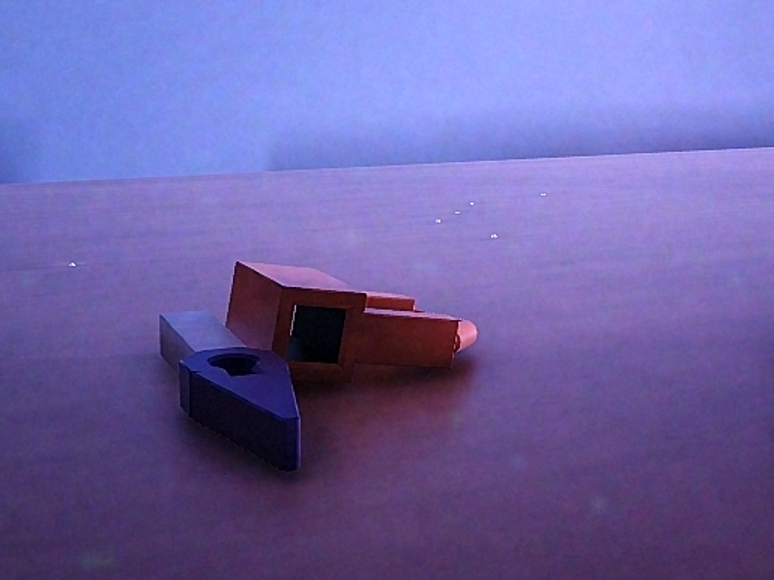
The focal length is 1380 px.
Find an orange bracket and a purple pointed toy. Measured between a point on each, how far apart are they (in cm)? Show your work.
Orange bracket: at (368, 320), depth ≈ 20.9 cm
Purple pointed toy: at (245, 397), depth ≈ 17.9 cm
Offset across the image ≈ 1.5 cm
Depth offset = 20.9 - 17.9 = 3.0 cm
Total distance = √(offset across the image² + depth offset²) = √(1.5² + 3.0²) = 3.4 cm
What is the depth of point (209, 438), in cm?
18.5
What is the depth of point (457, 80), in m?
2.008
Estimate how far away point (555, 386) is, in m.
0.213
